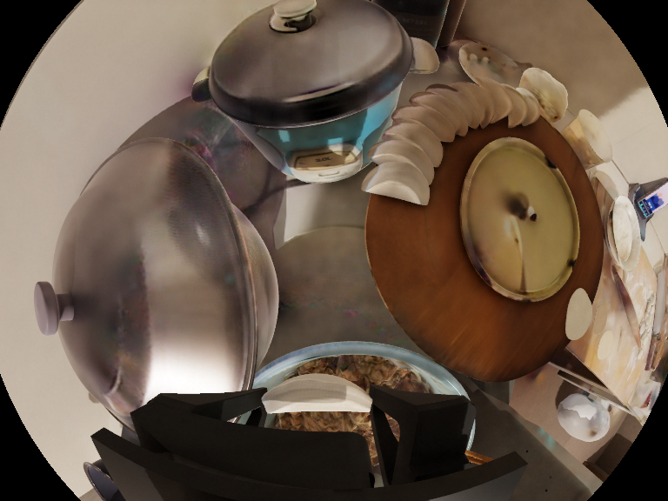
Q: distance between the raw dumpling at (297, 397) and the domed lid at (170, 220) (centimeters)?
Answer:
About 14.3 cm
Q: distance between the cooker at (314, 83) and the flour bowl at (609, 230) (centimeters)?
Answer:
About 65.1 cm
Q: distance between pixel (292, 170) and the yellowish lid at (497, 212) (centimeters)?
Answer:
About 26.3 cm
